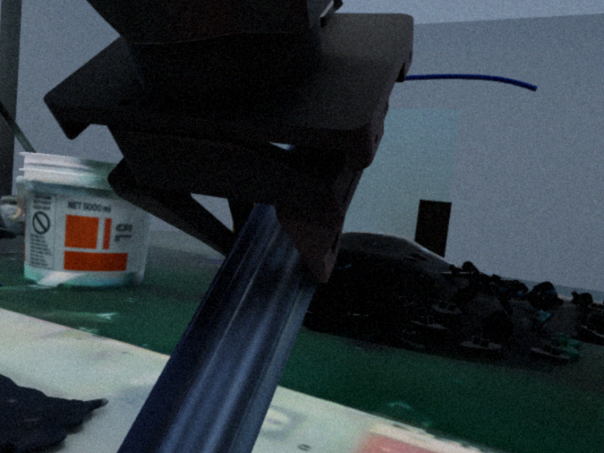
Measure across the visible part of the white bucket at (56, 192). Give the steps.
True size ≈ 20.1 cm
Edges: (70, 289), (86, 159)
Size in the image = √((86 − 70)² + (289 − 159)²) = 131 px
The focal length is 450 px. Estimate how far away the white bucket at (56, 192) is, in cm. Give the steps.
Depth = focal length × true size ÷ size in the image = 450 × 20.1 ÷ 131 = 69.0 cm
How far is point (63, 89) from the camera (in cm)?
13.8
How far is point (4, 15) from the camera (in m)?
1.312
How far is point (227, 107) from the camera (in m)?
0.119
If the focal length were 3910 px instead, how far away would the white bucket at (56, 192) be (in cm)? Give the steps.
Depth = focal length × true size ÷ size in the image = 3910 × 20.1 ÷ 131 = 599.9 cm
